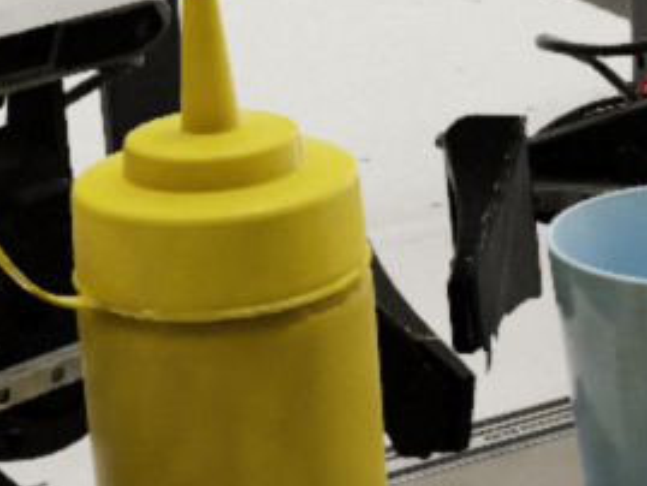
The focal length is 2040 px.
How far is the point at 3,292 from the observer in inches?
18.80

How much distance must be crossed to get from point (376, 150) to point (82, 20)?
529 mm

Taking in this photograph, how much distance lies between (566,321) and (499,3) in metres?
0.797

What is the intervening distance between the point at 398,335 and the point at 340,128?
56.3 centimetres

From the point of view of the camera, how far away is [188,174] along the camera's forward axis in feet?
1.335

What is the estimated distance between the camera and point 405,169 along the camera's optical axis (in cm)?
96.4

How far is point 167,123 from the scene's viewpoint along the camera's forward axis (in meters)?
0.428

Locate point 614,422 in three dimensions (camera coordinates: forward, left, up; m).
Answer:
(0.493, -0.070, -0.043)

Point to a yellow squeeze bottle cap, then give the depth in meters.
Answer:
(287, 227), 0.402 meters

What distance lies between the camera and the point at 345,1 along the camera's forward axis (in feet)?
4.294

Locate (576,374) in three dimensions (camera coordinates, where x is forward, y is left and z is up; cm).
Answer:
(50.2, -6.2, -3.2)

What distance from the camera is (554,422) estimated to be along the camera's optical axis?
63.8 cm

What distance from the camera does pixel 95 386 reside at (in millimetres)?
424

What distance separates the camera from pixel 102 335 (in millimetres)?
416
